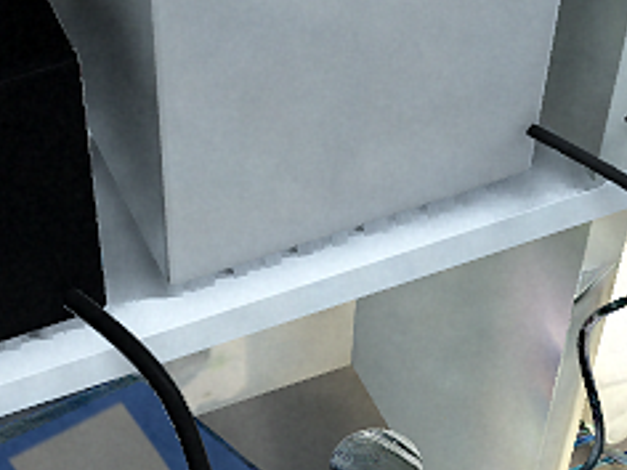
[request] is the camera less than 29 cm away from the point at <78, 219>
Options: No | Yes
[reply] No
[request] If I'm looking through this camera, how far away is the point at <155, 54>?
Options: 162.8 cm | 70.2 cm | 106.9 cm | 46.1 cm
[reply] 46.1 cm
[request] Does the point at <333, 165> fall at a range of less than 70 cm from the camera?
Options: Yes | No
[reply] Yes
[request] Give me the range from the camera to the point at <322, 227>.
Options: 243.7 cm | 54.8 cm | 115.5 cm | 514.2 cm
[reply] 54.8 cm
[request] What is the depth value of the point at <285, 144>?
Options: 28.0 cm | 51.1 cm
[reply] 51.1 cm
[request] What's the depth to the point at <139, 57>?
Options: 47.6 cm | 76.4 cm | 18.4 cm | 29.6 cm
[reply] 47.6 cm
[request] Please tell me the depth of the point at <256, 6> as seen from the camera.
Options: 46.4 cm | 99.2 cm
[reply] 46.4 cm
